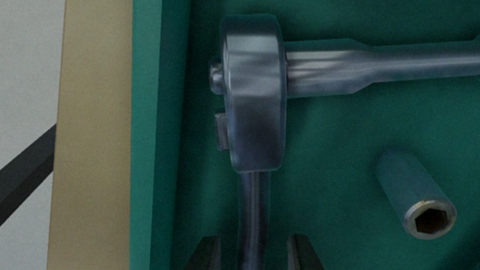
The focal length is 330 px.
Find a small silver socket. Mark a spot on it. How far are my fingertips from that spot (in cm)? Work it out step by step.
Where the fingertips would meet: pixel (254, 248), depth ≈ 9.7 cm
Small silver socket: pixel (393, 174), depth ≈ 8.4 cm
Ahead = object depth − fingertip depth = 8.4 − 9.7 = -1.3 cm
Right of the fingertips ≈ 3.6 cm
Down from the fingertips ≈ -2.4 cm
Straight-line distance = √(ahead² + right² + down²) = √((-1.3)² + 3.6² + (-2.4)²) = 4.5 cm
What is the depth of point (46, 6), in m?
0.786
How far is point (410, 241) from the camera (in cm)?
10.8
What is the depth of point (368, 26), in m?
0.080
